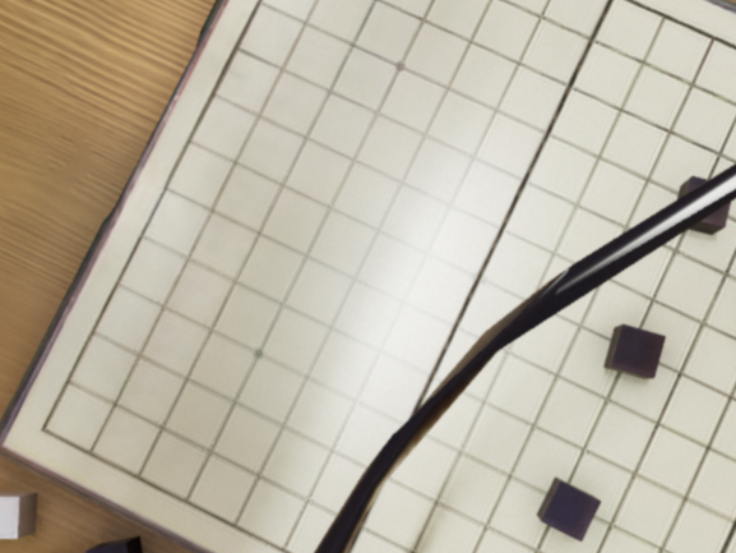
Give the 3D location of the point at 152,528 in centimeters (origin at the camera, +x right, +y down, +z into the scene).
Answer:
(-5.4, 6.4, 22.2)

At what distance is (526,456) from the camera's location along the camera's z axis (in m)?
0.22

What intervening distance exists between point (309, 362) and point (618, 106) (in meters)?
0.10

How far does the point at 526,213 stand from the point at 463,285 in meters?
0.03

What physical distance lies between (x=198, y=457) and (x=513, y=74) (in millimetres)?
128

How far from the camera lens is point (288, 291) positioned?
227 millimetres

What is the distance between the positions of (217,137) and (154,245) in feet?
0.11

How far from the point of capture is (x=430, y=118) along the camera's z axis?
0.23 metres

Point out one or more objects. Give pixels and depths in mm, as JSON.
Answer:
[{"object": "black cube", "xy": [624, 353], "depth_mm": 207}]

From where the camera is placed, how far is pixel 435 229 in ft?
0.74

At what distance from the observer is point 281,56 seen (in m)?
0.23

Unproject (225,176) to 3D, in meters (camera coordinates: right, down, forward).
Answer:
(-0.037, -0.026, 0.232)

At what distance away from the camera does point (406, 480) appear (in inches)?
8.58

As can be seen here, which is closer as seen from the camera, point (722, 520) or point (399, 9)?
point (722, 520)

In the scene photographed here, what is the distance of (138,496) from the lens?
22.3cm

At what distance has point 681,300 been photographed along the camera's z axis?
21.8 centimetres
